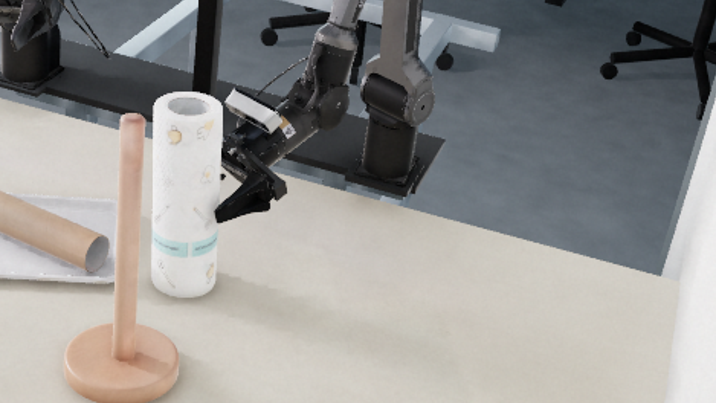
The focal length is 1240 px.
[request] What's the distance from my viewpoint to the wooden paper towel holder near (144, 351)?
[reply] approx. 1.40 m
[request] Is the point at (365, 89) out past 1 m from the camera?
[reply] yes
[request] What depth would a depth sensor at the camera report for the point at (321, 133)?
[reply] approx. 1.91 m
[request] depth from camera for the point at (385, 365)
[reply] approx. 1.48 m
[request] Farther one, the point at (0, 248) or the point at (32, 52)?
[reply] the point at (32, 52)
